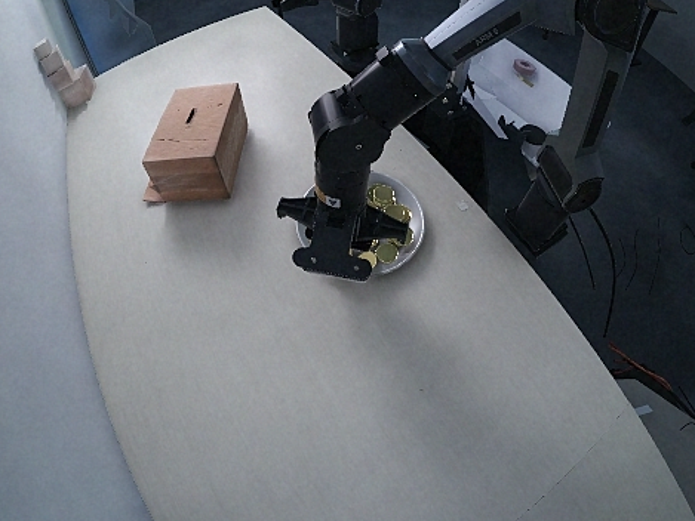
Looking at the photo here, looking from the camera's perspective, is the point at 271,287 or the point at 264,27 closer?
the point at 271,287

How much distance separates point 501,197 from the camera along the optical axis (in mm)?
581

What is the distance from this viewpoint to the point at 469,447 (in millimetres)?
418

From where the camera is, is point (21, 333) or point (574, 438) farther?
point (574, 438)

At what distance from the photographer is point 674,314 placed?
1268mm

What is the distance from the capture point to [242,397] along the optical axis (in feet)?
1.473

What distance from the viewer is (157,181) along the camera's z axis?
0.549m

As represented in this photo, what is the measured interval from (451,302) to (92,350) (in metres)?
0.555

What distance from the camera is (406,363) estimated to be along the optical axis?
0.474 m

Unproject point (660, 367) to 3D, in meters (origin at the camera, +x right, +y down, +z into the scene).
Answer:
(1.363, 0.479, 1.154)

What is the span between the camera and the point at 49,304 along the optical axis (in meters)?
0.403

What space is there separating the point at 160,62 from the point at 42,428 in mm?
947

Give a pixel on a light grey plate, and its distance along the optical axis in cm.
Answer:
(408,252), 54.5 cm

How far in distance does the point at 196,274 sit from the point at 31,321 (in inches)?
10.26

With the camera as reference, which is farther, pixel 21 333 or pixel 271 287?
pixel 271 287

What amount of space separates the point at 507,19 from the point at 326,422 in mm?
467

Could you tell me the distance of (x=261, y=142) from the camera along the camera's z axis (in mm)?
666

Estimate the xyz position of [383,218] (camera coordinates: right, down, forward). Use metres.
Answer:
(0.044, -0.052, 0.451)

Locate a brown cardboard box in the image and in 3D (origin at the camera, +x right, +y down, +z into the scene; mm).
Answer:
(188, 148), at (-248, -173, 520)

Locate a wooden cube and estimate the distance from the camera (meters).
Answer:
[76,92], 0.734 meters
